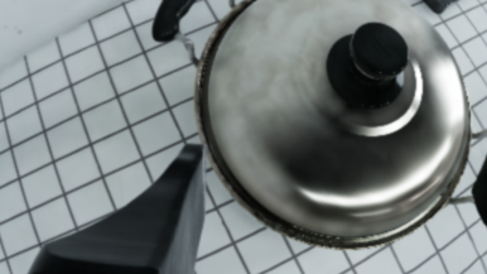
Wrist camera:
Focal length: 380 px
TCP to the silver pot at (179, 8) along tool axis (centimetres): 17.5
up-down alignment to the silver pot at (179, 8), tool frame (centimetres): up 2.2
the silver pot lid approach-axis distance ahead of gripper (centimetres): 9.6
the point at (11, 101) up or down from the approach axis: down
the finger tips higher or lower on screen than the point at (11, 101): lower
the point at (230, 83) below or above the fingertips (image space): above
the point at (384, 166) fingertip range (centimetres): 11.2
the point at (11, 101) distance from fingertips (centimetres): 42.0
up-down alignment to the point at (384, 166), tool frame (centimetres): down 5.4
